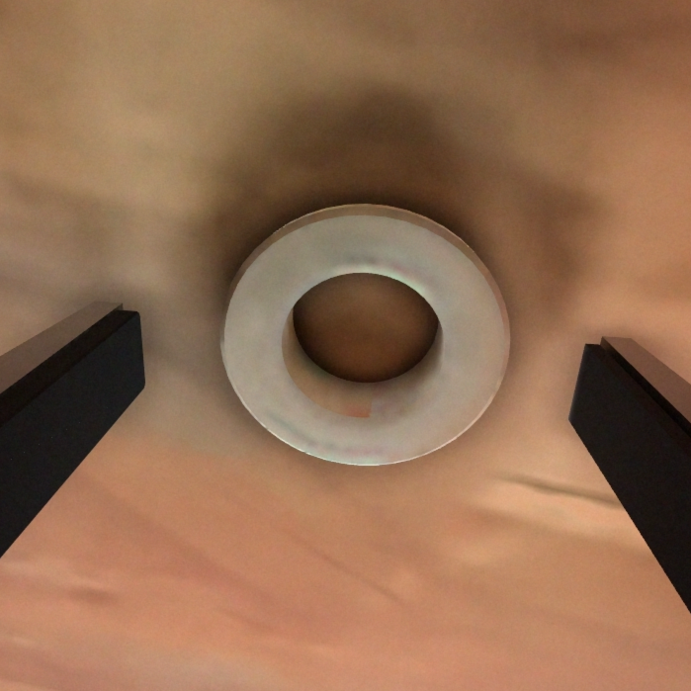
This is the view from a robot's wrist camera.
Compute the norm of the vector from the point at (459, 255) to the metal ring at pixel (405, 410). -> Somewhere around 2.5 centimeters.
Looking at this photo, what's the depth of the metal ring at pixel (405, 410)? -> 8.6 centimeters or so.
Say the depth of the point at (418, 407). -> About 8.5 centimeters.
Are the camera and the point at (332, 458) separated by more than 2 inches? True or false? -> True.
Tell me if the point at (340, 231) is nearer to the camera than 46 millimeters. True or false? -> False.
